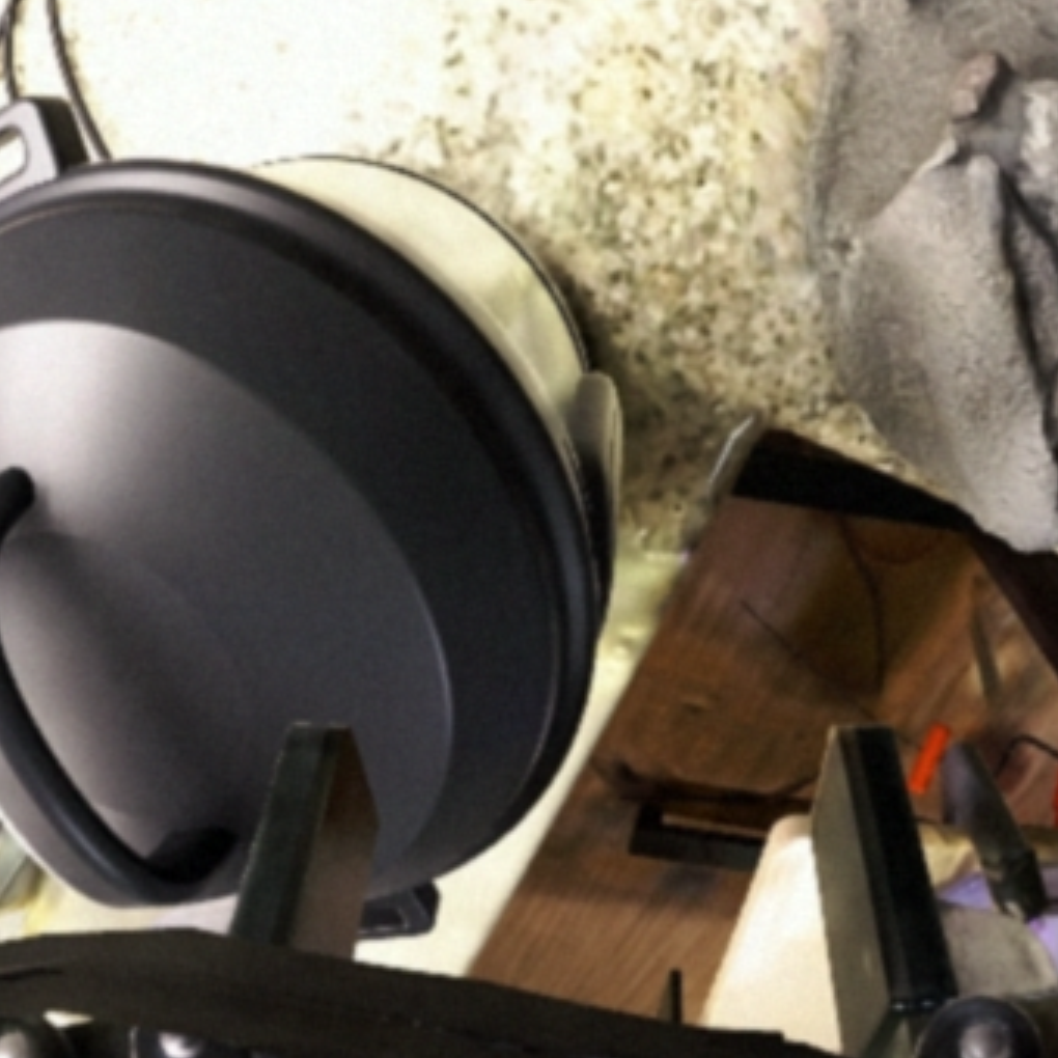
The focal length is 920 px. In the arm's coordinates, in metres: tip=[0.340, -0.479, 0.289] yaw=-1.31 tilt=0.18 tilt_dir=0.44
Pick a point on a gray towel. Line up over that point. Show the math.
Gray towel: at (994, 150)
Spot straight below the gripper: (628, 275)
Error right in the picture ~ 0.152 m
Error up in the picture ~ 0.071 m
Picture right, in the arm's axes = (cos(yaw), sin(yaw)) = (cos(-1.31), sin(-1.31)) = (0.258, -0.966)
Picture up, in the arm's axes = (-sin(yaw), cos(yaw)) = (0.966, 0.258)
Move = error right * picture right + error up * picture up = 0.152 * (0.258, -0.966) + 0.071 * (0.966, 0.258) = (0.108, -0.129) m
Goal = tip + move = (0.340, -0.479) + (0.108, -0.129) = (0.448, -0.608) m
Distance to move = sqrt(0.108**2 + (-0.129)**2) = 0.168 m
Lined up before the move (within 0.02 m)? 0.168 >= 0.02, so no
